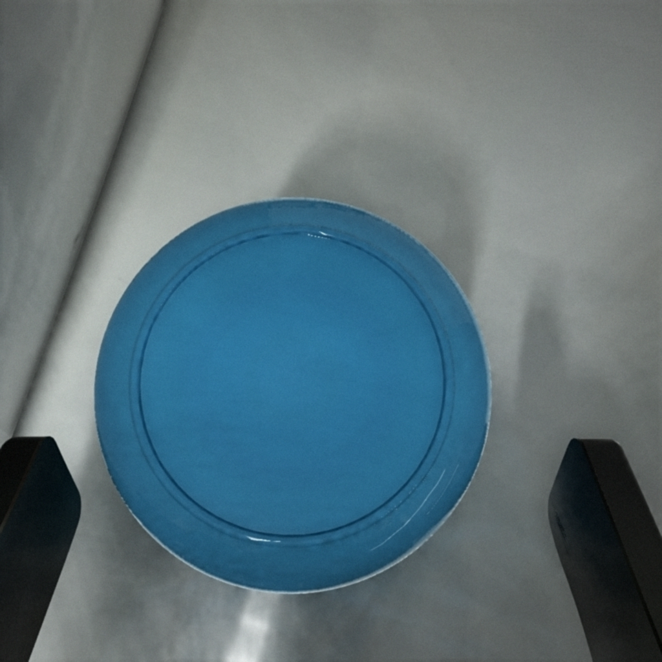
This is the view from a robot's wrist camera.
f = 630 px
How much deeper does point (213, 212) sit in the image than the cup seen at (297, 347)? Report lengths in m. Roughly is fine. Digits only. 0.10
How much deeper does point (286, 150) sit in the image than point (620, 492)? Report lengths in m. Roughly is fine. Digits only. 0.10
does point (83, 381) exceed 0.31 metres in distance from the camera No.
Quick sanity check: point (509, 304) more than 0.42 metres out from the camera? No.
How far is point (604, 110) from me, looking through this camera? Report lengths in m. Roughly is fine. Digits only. 0.19
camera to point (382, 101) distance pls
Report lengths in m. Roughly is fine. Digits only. 0.19
